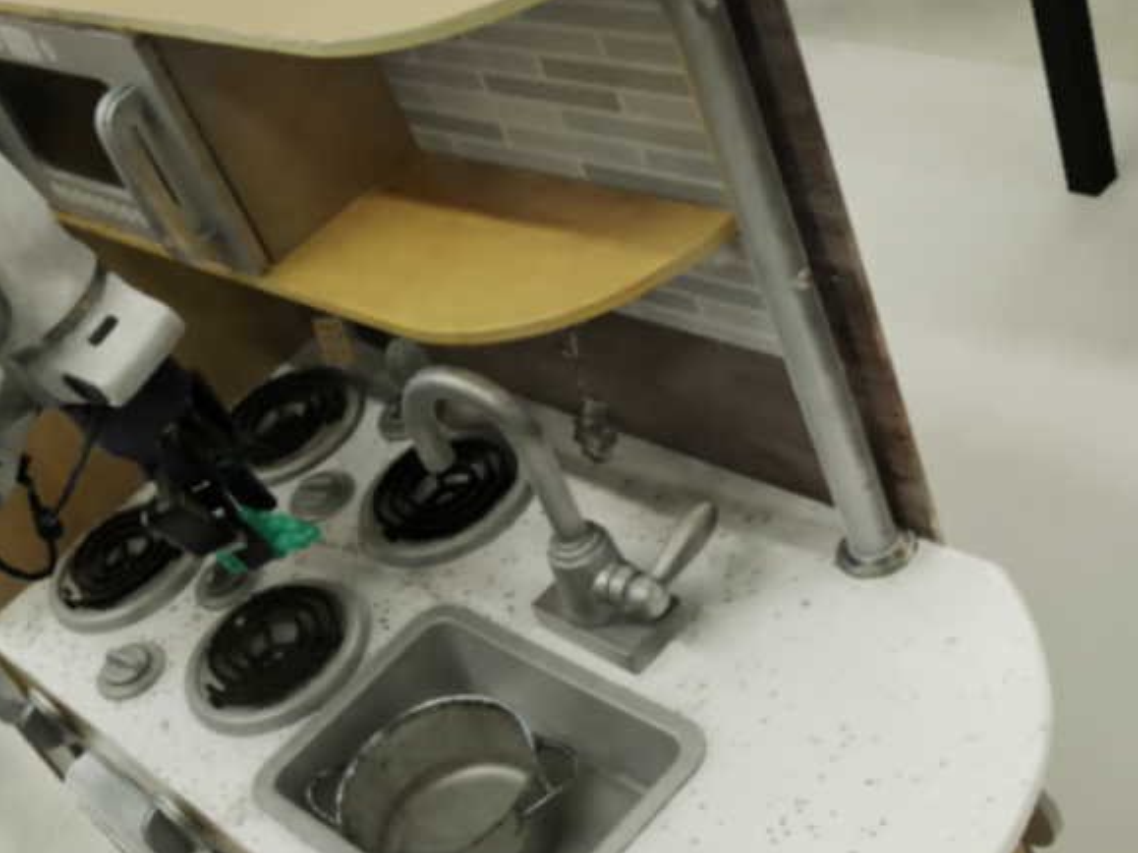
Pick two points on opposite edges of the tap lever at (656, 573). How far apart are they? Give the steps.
Actual size ~ 8.0 cm
Edges: (619, 611), (717, 513)
Size in the image = sqrt((717 - 619)**2 + (611 - 513)**2) = 139 px
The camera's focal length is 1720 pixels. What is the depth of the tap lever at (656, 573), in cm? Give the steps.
Depth = focal length * actual size / size in the image = 1720 * 8.0 / 139 = 99.0 cm
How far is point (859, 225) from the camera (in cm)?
220.6
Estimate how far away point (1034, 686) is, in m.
0.89
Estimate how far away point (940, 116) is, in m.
2.30
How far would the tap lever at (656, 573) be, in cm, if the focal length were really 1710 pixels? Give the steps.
Depth = focal length * actual size / size in the image = 1710 * 8.0 / 139 = 98.4 cm
